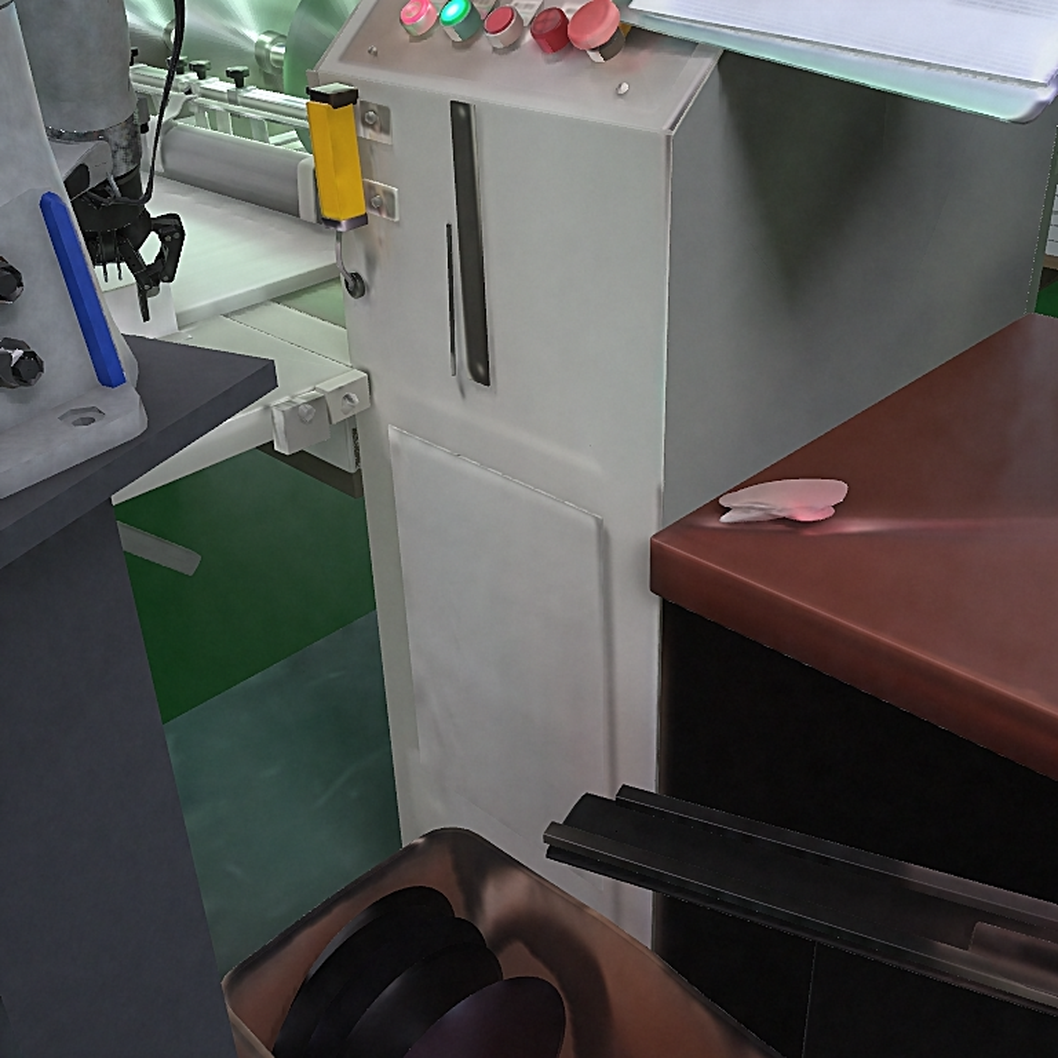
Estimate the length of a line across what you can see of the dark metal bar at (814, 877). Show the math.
Physical span ≈ 5.7 cm
Opposite edges: (797, 935), (826, 840)
Span in pixels = √((826 − 797)² + (935 − 840)²) = 99 px
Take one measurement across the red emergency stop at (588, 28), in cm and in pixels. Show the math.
Physical span ≈ 3.8 cm
Opposite edges: (573, 44), (613, 4)
Span in pixels = √((613 − 573)² + (44 − 4)²) = 57 px
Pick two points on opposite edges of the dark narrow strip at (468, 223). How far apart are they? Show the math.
Physical span ≈ 23.0 cm
Opposite edges: (462, 102), (477, 382)
Span in pixels = √((477 − 462)² + (382 − 102)²) = 280 px
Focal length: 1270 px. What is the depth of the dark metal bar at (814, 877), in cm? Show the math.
Distance = focal length × physical span ÷ span in pixels = 1270 × 5.7 ÷ 99 = 73.1 cm
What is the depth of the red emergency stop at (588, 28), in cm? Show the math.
Distance = focal length × physical span ÷ span in pixels = 1270 × 3.8 ÷ 57 = 84.7 cm
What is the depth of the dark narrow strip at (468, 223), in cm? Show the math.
Distance = focal length × physical span ÷ span in pixels = 1270 × 23.0 ÷ 280 = 104.3 cm
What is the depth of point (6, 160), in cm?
42.5
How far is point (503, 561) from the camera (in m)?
1.157
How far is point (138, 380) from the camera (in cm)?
50.3
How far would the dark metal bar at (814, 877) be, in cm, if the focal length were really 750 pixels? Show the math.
Distance = focal length × physical span ÷ span in pixels = 750 × 5.7 ÷ 99 = 43.2 cm
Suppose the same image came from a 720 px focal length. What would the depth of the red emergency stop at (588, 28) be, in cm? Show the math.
Distance = focal length × physical span ÷ span in pixels = 720 × 3.8 ÷ 57 = 48.0 cm
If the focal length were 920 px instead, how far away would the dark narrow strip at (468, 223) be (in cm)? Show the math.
Distance = focal length × physical span ÷ span in pixels = 920 × 23.0 ÷ 280 = 75.6 cm
